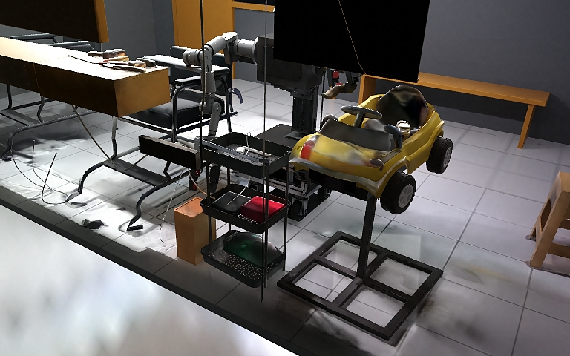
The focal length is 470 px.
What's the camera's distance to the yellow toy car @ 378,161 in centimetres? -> 166 cm
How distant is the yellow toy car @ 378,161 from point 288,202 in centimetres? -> 70 cm
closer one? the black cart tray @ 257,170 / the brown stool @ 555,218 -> the black cart tray
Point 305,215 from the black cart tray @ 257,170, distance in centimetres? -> 98 cm
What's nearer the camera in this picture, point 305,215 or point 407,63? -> point 407,63
